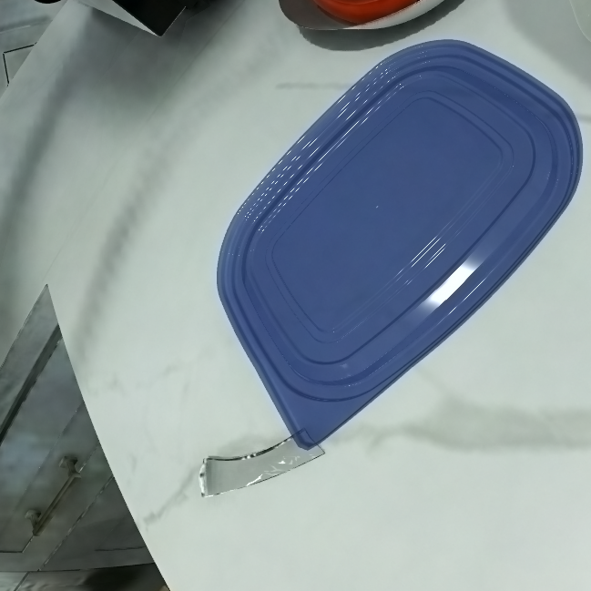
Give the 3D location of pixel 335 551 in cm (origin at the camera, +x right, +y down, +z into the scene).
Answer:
(1.4, 9.7, 16.5)

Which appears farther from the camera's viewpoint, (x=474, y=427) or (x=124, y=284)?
(x=124, y=284)

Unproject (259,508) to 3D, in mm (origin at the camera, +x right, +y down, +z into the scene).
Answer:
(-15, 90, 189)

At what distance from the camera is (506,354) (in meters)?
0.150

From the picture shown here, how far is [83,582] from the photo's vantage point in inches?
29.92

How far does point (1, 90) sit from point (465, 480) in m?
0.964

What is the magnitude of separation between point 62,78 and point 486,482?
61.5 centimetres

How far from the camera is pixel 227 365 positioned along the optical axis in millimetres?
220

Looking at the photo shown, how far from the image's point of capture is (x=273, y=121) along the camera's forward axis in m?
0.248

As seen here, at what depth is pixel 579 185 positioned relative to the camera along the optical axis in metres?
0.146

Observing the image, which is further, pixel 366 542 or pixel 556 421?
pixel 366 542

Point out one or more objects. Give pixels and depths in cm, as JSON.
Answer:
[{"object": "blue plastic lid", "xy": [444, 147], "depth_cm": 17.4}]

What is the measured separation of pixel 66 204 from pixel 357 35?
0.923 ft

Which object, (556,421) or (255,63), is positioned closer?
(556,421)

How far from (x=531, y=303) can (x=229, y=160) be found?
180 mm

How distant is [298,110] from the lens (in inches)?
9.43

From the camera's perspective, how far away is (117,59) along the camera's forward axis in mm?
420

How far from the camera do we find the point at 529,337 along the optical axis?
0.480 ft
